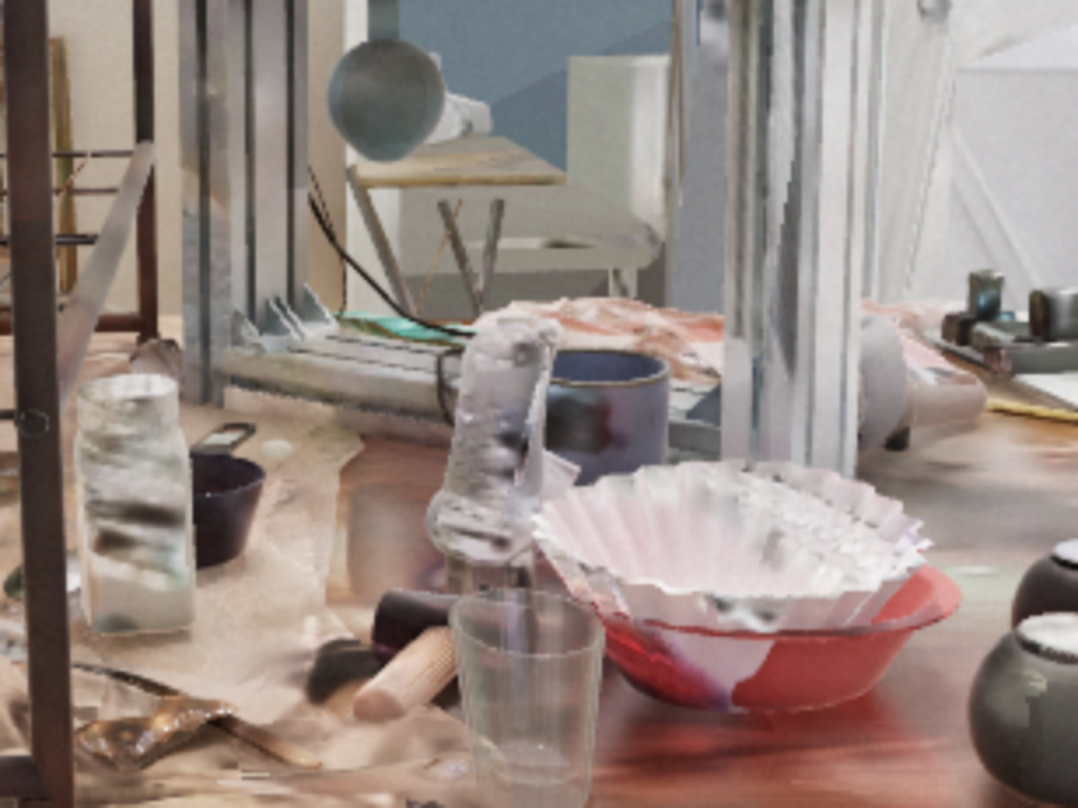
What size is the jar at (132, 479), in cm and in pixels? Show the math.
True size ~ 10.7 cm
Opposite edges: (127, 374), (141, 633)
Size in the image = sqrt((141 - 127)**2 + (633 - 374)**2) = 259 px
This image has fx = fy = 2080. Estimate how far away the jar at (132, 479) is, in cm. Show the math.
Distance from the camera = focal length * true size / size in the image = 2080 * 10.7 / 259 = 85.9 cm
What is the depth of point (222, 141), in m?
1.24
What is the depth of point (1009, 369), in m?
1.33
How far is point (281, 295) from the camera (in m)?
1.30
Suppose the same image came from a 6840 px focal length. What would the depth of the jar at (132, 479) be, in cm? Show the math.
Distance from the camera = focal length * true size / size in the image = 6840 * 10.7 / 259 = 282.6 cm
